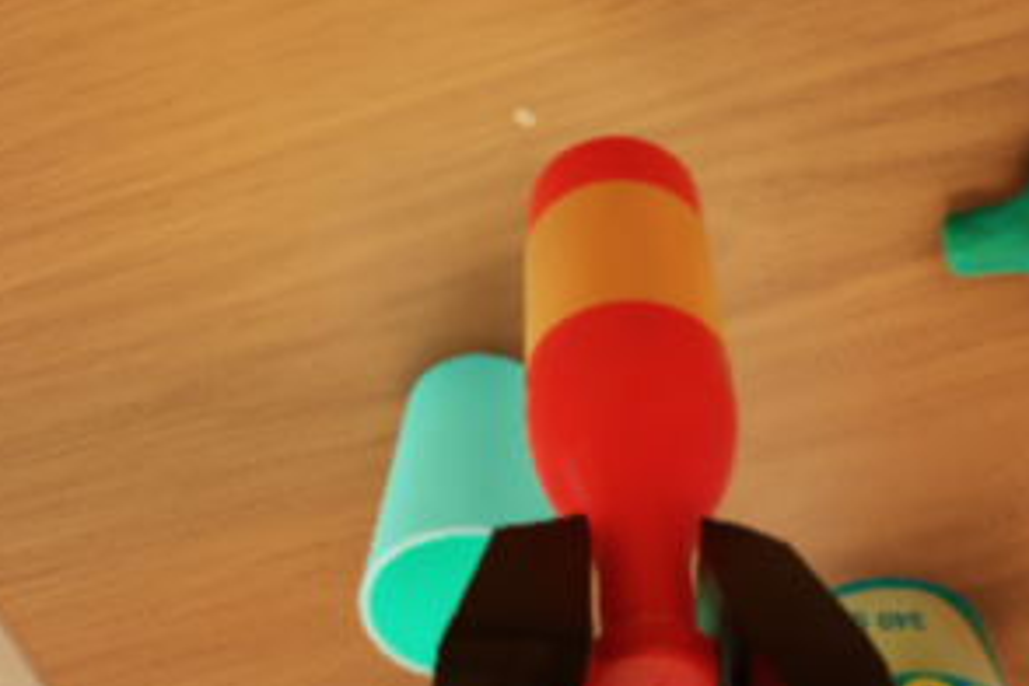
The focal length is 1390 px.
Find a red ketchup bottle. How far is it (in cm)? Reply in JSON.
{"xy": [659, 351], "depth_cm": 20.0}
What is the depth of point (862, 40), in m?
0.302
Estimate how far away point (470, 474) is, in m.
0.305
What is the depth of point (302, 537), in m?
0.382
